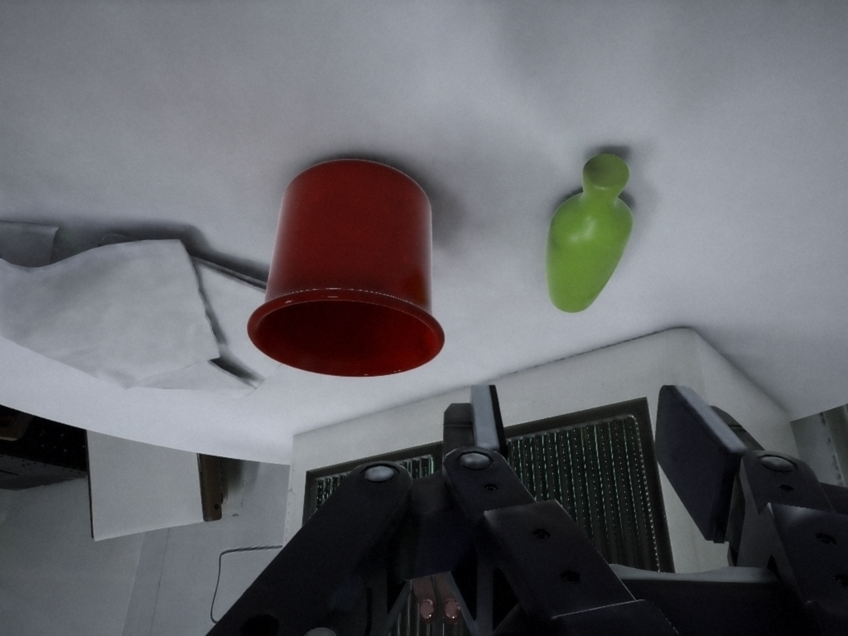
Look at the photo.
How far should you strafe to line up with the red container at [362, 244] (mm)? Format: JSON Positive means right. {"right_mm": -68}
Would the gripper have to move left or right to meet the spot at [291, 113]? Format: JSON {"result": "left"}
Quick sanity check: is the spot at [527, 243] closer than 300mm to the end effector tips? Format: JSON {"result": true}
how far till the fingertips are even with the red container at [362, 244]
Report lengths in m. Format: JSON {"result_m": 0.115}
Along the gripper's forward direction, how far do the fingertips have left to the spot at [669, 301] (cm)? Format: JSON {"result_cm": 26.1}
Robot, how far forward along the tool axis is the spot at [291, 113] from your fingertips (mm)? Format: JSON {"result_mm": 133}
